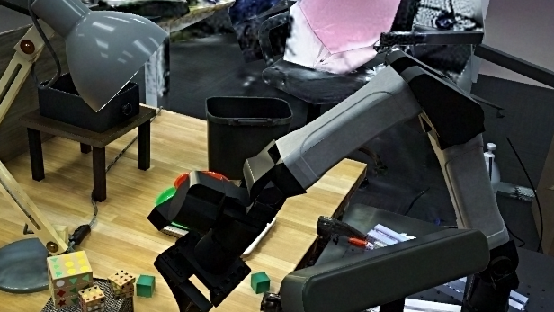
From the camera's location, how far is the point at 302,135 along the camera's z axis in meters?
0.810

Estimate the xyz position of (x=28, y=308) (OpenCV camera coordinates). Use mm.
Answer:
(-397, 244, 1033)

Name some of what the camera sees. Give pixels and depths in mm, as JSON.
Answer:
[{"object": "small dark wooden stand", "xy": [97, 139], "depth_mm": 1258}, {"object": "lamp", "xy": [100, 48], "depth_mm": 847}]

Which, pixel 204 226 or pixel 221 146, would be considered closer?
pixel 204 226

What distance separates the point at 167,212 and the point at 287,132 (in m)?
0.578

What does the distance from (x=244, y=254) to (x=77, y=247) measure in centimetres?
30.6

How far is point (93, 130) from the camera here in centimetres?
128.7

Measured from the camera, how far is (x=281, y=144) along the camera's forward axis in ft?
2.702

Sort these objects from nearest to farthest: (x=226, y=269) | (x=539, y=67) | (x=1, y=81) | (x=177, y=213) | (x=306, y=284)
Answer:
(x=306, y=284) → (x=177, y=213) → (x=226, y=269) → (x=1, y=81) → (x=539, y=67)

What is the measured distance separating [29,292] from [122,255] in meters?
0.174

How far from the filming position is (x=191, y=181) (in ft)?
2.653

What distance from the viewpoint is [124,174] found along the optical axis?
4.719ft

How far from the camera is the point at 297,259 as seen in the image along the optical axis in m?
1.211

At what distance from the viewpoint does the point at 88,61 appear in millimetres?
851

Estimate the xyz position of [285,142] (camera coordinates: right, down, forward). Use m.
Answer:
(0.011, -0.017, 0.822)

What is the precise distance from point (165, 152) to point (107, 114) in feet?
0.944

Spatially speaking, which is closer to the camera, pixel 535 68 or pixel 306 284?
pixel 306 284

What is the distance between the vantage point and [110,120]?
129.5 cm
